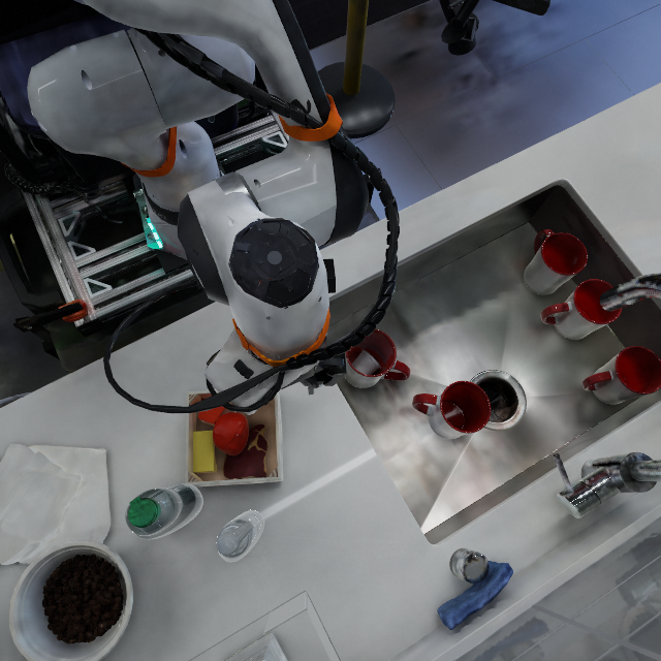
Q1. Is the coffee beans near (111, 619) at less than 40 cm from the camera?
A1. no

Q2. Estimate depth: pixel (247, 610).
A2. 76.5 cm

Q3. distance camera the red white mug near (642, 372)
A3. 101.5 cm

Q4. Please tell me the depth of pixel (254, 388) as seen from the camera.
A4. 53.4 cm

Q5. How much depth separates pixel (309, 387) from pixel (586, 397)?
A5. 34.8 cm

